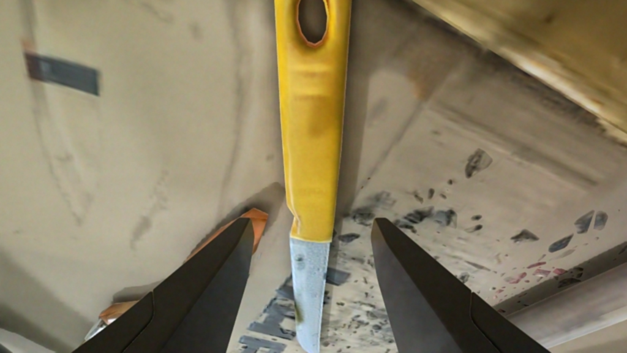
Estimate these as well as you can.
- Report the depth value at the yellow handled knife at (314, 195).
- 11.4 centimeters
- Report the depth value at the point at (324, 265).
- 14.8 centimeters
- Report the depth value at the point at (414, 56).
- 9.6 centimeters
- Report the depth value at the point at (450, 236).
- 14.6 centimeters
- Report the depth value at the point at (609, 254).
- 15.3 centimeters
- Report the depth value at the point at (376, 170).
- 12.3 centimeters
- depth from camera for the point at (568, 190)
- 12.9 centimeters
